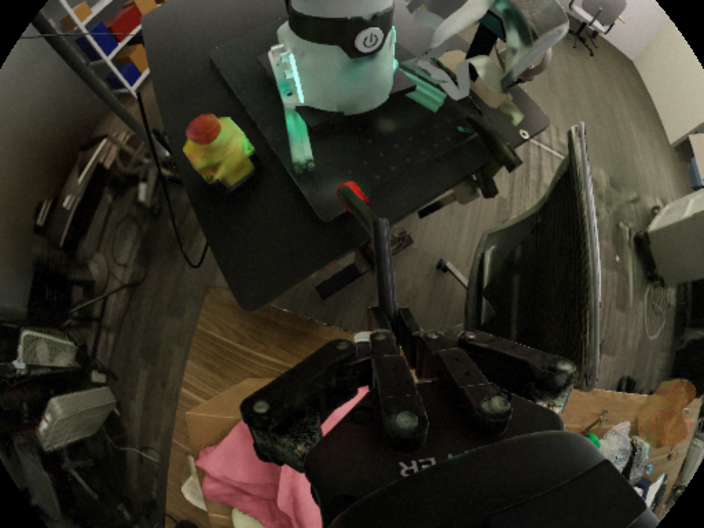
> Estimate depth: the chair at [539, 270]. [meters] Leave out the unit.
0.569
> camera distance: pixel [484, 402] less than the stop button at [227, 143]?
Yes
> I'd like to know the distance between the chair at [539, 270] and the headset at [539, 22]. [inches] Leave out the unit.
21.3
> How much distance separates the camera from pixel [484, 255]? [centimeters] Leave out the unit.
81.8
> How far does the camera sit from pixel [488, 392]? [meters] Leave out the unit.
0.071
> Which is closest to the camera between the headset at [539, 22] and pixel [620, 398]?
headset at [539, 22]
